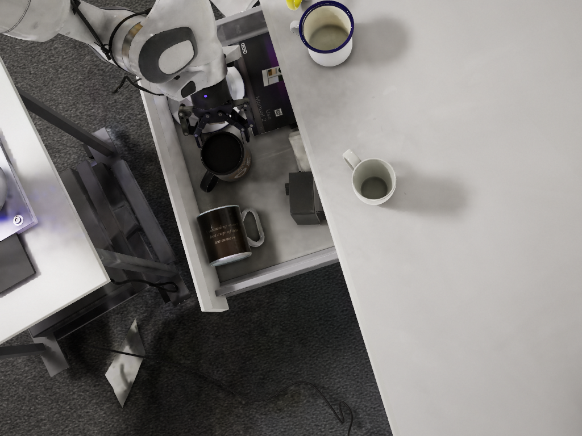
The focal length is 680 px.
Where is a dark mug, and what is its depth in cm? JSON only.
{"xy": [229, 238], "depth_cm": 130.5}
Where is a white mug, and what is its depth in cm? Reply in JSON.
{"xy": [328, 22], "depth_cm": 120.8}
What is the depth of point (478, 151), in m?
1.16
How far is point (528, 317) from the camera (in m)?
1.11
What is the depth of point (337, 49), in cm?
112.8
